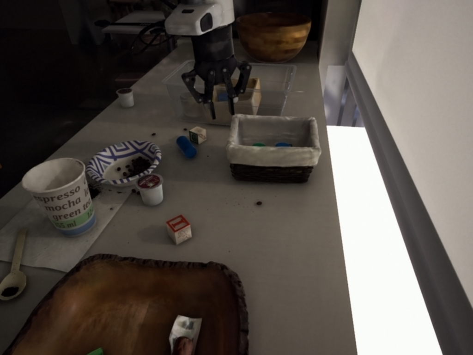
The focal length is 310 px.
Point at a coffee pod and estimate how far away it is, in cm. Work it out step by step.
Pixel: (154, 186)
Edges: (149, 173), (149, 205)
Size in pixels = 205 - 173 = 32 px
True size: about 6.1 cm
Depth = focal length * true size / size in pixels = 310 * 6.1 / 32 = 59.1 cm
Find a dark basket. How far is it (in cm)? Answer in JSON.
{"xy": [284, 129], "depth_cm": 70.1}
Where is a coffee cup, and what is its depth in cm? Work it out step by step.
Pixel: (67, 212)
Edges: (43, 162), (94, 226)
Size in pixels = sqrt((94 - 43)^2 + (226 - 162)^2) = 82 px
True size: about 13.2 cm
Depth = focal length * true size / size in pixels = 310 * 13.2 / 82 = 49.9 cm
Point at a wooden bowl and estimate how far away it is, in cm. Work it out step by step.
Pixel: (282, 39)
Edges: (239, 37), (307, 37)
Size in pixels = 307 - 239 = 68 px
True size: about 26.5 cm
Depth = focal length * true size / size in pixels = 310 * 26.5 / 68 = 120.8 cm
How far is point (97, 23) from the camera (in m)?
1.870
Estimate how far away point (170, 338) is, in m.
0.358
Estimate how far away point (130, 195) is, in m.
0.617
